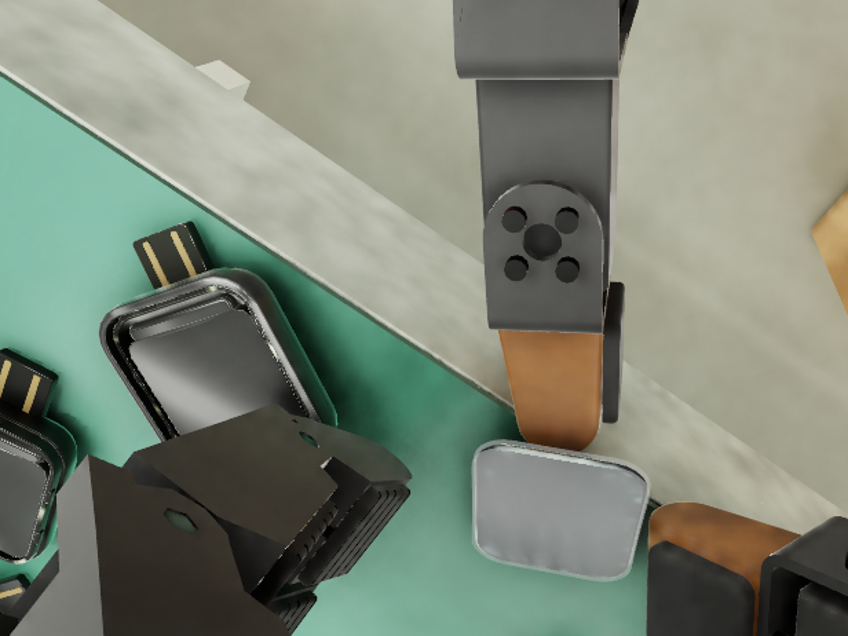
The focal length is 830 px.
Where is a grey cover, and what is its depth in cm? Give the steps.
Location: (592, 525)
Edges: (472, 496), (641, 525)
Size in pixels = sqrt((641 - 472)^2 + (525 - 496)^2) = 171 px
True size: about 3.4 cm
Depth = focal length * true size / size in pixels = 830 * 3.4 / 171 = 16.5 cm
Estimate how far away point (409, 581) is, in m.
0.194
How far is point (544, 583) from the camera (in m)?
0.188
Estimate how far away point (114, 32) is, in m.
0.189
